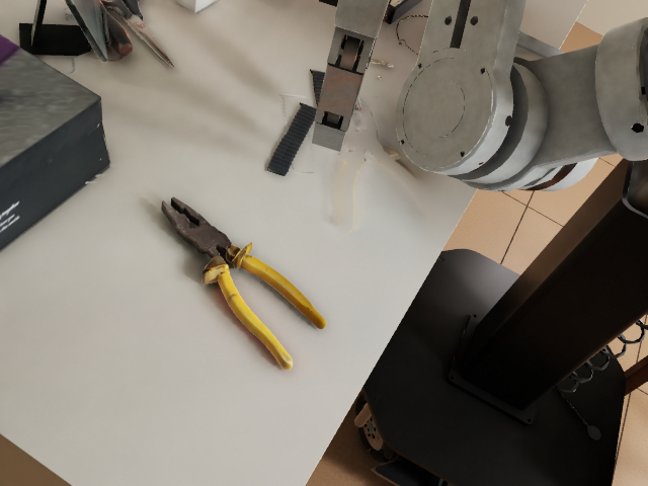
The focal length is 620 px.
Operator: Quick one: depth of the black gift box located at column 91, row 155? Report lengths in inches. Reply in plain English.
Robot: Around 25.0 inches.
Operator: Quick one: depth of the yellow handled pliers located at column 206, row 234? Report lengths in inches. Reply in plain English.
Robot: Around 24.5 inches.
Operator: Quick one: depth of the long black watch strap located at column 300, row 122? Report lengths in inches. Reply in plain English.
Robot: Around 30.7 inches.
Operator: Quick one: depth of the dark grey tablet located at column 88, row 14? Report lengths in inches. Reply in plain English.
Robot: Around 27.8 inches.
Operator: Quick one: depth of the spot at pixel column 379, row 373? Report lengths in inches. Reply in plain English.
Robot: Around 45.6 inches.
Operator: Quick one: depth of the spot at pixel column 144, row 203? Report lengths in inches. Reply in plain English.
Robot: Around 25.6 inches.
Operator: am i right that the spot at pixel column 514, row 42 is further from camera than the spot at pixel column 371, row 110
Robot: No
Operator: How far is the long black watch strap located at column 300, row 122 away from the yellow handled pliers located at column 206, row 234? Report lengths in inches. Reply in plain English.
Robot: Looks like 9.0 inches.
